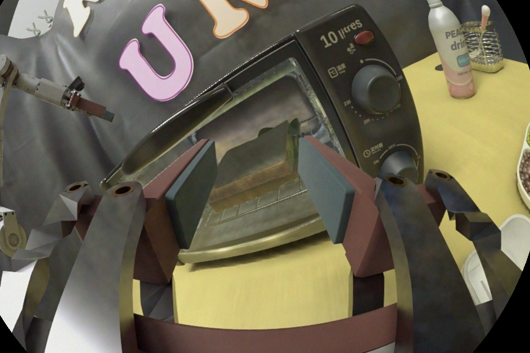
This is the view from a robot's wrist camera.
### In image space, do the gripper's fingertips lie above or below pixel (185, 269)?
The gripper's fingertips appear above pixel (185, 269) in the photo.

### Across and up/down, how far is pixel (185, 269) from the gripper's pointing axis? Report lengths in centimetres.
The sideways and vertical offset from the gripper's axis to pixel (185, 269) is 12.2 centimetres left and 25.6 centimetres down.

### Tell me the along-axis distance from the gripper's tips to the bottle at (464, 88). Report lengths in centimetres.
Still 12.9 centimetres.

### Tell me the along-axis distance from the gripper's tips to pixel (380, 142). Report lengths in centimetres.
Still 3.5 centimetres.

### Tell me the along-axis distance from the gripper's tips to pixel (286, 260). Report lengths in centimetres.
Still 6.8 centimetres.

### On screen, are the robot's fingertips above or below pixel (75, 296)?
The robot's fingertips appear above pixel (75, 296) in the image.

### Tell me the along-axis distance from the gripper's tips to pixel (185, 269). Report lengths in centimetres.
Still 12.7 centimetres.

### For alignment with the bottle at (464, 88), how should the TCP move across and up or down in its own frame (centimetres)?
The gripper should go 37.3 centimetres right and 8.9 centimetres up.

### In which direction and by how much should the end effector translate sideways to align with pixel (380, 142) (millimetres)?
Close to 101 millimetres right.

